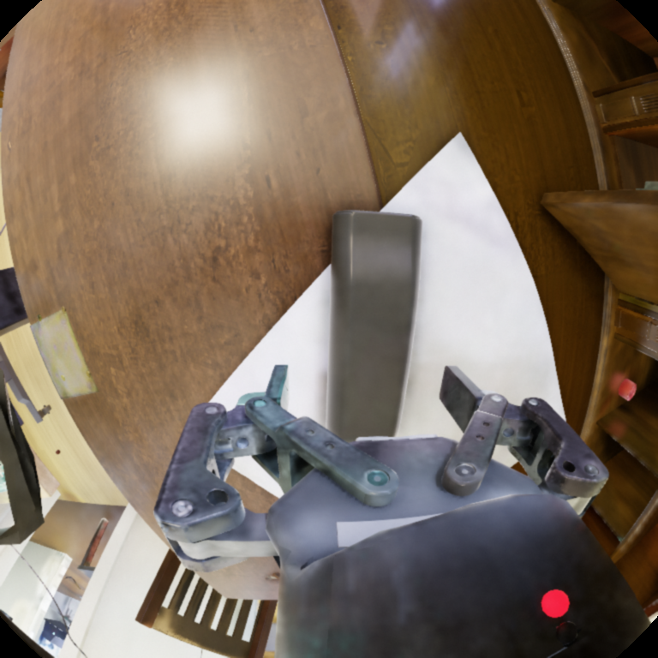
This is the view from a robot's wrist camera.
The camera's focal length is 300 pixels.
- From this vantage point, how far off is the surface at <298, 81> (centimetres)?
- 14.7 cm from the camera.
- From this vantage point, how far off is the dark elongated block at <362, 394> (centimetres)?
- 18.6 cm from the camera.
- From this vantage point, how far off is the dark brown chair at <259, 639> (centimetres)?
- 44.7 cm from the camera.
- From this vantage point, how far off is the surface at <291, 35> (centimetres)?
- 13.3 cm from the camera.
